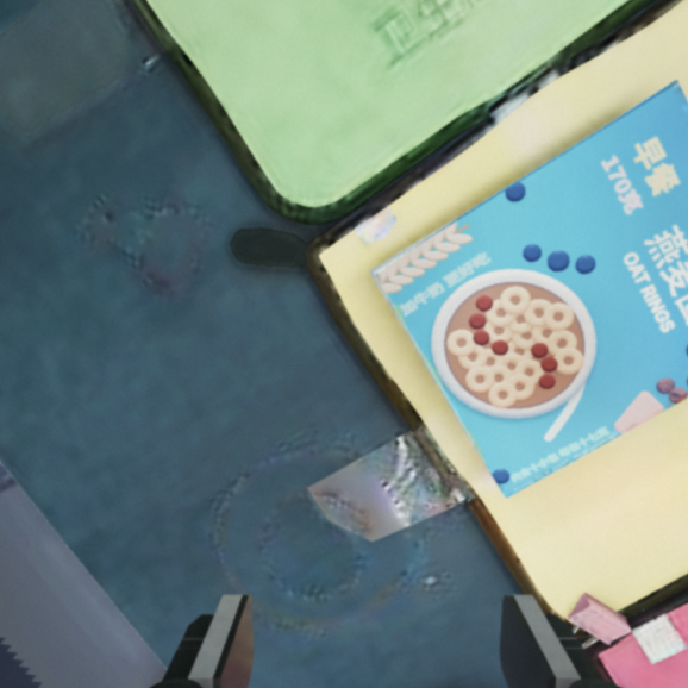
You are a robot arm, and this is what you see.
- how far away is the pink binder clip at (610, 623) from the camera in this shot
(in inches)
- 14.1 inches.
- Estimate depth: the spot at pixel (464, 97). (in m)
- 0.347 metres.
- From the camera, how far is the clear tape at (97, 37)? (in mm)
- 354 millimetres.
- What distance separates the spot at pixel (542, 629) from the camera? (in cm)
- 13.7 centimetres.
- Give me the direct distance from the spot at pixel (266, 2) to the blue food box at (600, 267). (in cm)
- 21.7 centimetres.
